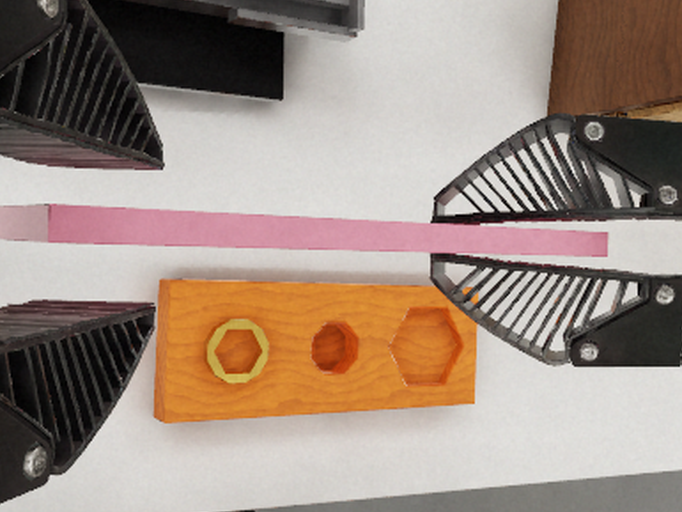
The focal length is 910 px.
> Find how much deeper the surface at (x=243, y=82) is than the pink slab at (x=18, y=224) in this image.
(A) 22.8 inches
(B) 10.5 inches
B
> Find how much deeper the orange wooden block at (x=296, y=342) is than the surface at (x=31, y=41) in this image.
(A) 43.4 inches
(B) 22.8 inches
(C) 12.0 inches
C
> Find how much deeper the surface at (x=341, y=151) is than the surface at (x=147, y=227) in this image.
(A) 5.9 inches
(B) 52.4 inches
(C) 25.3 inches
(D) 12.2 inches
D
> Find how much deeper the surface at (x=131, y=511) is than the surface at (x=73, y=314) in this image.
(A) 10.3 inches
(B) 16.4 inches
A
